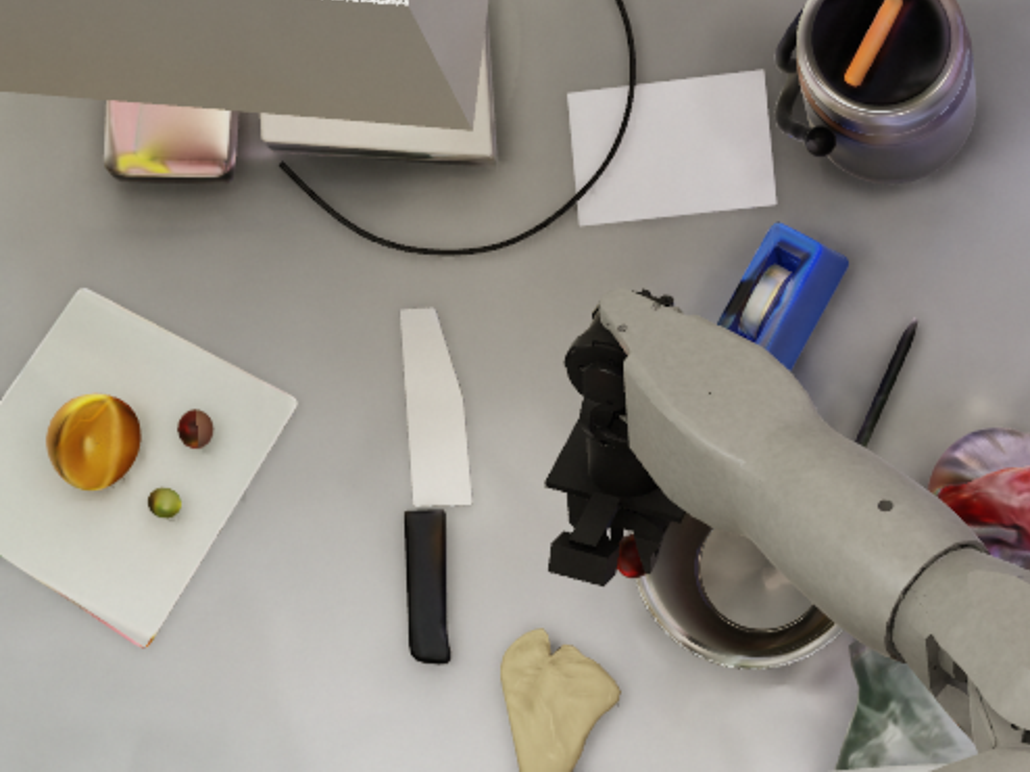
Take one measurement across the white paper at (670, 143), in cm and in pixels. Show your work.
Physical size ≈ 10.5 cm
Edge pixels: (664, 81), (678, 214)
Apparent size = sqrt((678 - 664)^2 + (214 - 81)^2) = 134 px
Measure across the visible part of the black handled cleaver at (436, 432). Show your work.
Physical size ≈ 15.4 cm
Edge pixels: (425, 307), (443, 506)
Apparent size = sqrt((443 - 425)^2 + (506 - 307)^2) = 200 px
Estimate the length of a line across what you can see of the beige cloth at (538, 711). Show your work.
Physical size ≈ 8.8 cm
Edge pixels: (515, 748), (579, 648)
Apparent size = sqrt((579 - 515)^2 + (748 - 648)^2) = 119 px
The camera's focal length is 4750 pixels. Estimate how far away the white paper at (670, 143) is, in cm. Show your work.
Distance from the camera = focal length * physical size / apparent size = 4750 * 10.5 / 134 = 372.2 cm
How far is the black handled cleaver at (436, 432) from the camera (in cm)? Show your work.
Distance from the camera = focal length * physical size / apparent size = 4750 * 15.4 / 200 = 365.8 cm
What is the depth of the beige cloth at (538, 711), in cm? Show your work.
Distance from the camera = focal length * physical size / apparent size = 4750 * 8.8 / 119 = 351.3 cm
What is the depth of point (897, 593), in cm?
304.7
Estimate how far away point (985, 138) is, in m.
3.622
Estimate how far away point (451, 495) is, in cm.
358.6
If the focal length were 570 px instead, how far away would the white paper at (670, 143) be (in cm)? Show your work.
Distance from the camera = focal length * physical size / apparent size = 570 * 10.5 / 134 = 44.7 cm
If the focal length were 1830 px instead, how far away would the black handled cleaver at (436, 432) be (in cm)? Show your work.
Distance from the camera = focal length * physical size / apparent size = 1830 * 15.4 / 200 = 140.9 cm
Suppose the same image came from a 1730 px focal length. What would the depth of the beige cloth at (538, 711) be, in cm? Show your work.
Distance from the camera = focal length * physical size / apparent size = 1730 * 8.8 / 119 = 127.9 cm
